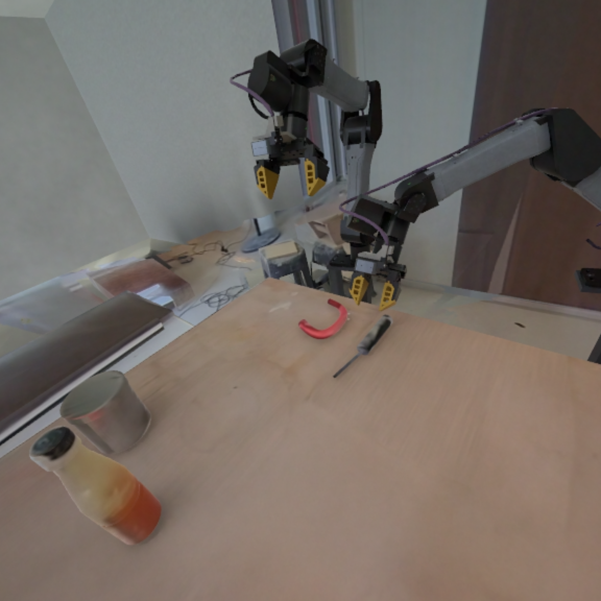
Q: Ranking the grey metal cylinder and the screwdriver by distance from the camera, which comes out farther? Format: JSON
A: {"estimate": "screwdriver"}
Q: Quick question, how long is the grey metal cylinder in centimetres? Format: JSON
A: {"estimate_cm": 14.5}
